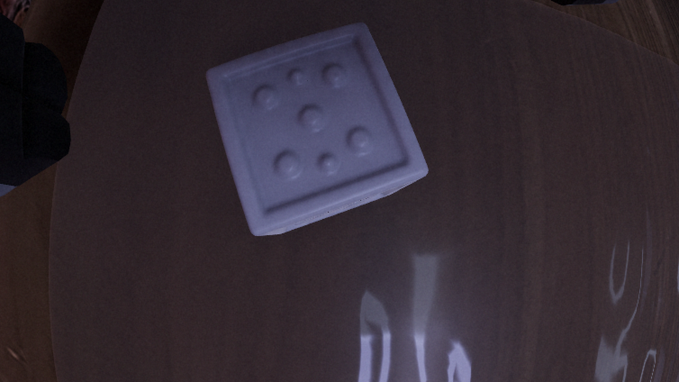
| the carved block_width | 5.1 centimeters |
